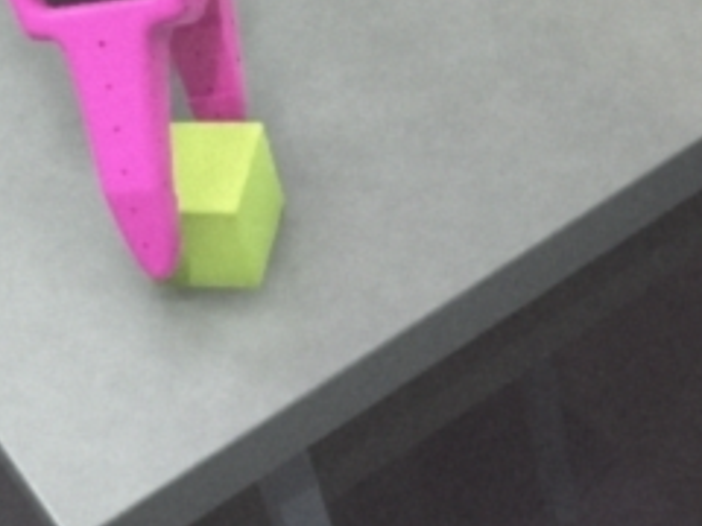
- 3D dist the surface at [106, 474] to the surface at [466, 179]: 4.8 inches.
- camera depth of the surface at [466, 179]: 19.6 inches.
- the surface at [563, 395] vs the surface at [106, 474] closest: The surface at [106, 474].
